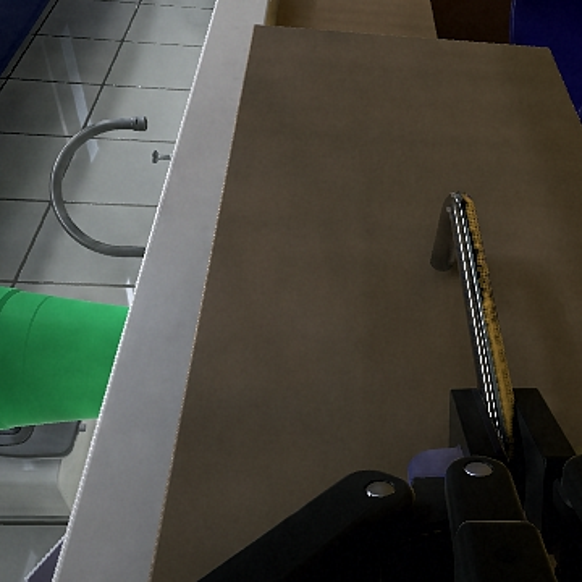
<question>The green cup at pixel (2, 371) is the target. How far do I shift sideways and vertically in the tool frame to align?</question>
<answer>8.6 inches left and 2.1 inches down</answer>
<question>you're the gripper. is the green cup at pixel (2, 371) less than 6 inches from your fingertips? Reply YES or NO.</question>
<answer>NO</answer>
